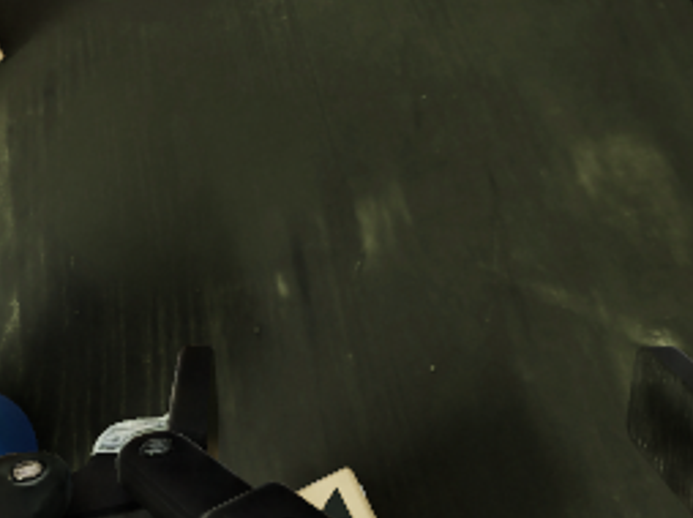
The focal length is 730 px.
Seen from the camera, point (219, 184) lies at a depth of 30.6 cm.
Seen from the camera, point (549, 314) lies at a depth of 28.4 cm.
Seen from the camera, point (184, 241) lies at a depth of 29.9 cm.
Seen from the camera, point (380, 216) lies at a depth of 29.9 cm.
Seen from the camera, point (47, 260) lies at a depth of 29.8 cm.
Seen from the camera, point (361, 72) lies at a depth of 32.1 cm.
